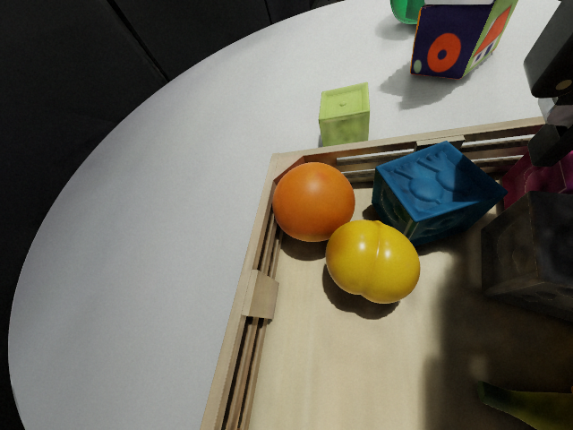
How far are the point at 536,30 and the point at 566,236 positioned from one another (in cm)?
35.6

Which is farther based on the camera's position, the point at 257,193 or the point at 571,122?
the point at 257,193

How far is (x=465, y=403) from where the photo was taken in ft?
0.359

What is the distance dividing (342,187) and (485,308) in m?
0.126

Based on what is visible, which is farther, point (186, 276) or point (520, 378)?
point (186, 276)

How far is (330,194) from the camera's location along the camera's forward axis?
0.140 meters

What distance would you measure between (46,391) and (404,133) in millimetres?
498

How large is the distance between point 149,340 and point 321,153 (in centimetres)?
26.0

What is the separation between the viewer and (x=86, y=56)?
25.26 inches

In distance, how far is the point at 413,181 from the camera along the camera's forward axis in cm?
13.4

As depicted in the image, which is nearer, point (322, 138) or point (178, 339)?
point (178, 339)

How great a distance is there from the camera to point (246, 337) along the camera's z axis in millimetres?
136

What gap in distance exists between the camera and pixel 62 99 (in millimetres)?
600

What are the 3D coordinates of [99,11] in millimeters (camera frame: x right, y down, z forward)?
(-661, -721, 662)

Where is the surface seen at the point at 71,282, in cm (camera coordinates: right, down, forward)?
(-32.2, 10.1, 28.0)

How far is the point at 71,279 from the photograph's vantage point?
284 mm

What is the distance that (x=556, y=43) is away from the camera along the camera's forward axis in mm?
74
